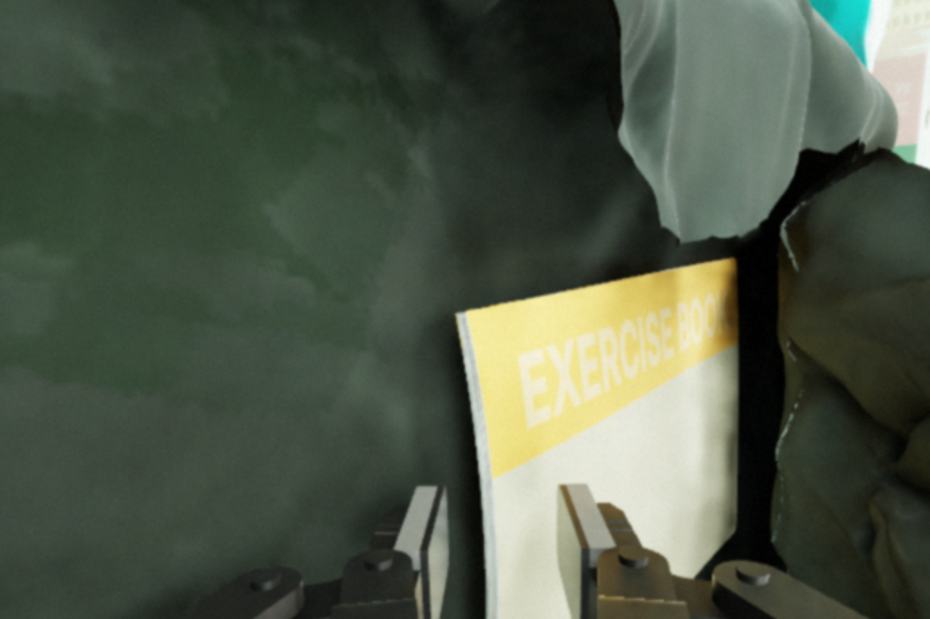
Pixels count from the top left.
(1) Work out how far the gripper fingertips are from the surface at <561, 65>.
Solution: Roughly 5.3 inches.
(2) In the end effector's frame, what displacement reaches the surface at <840, 122>?
Solution: 4.6 inches to the right, 4.2 inches up, 3.9 inches forward.
(3) How much does the wrist need to advance for the fingertips to be even with the surface at <767, 408>?
Solution: Roughly 8.8 inches.
(4) I'm aiming for the surface at <767, 408>: left or right from here?
Solution: Right.
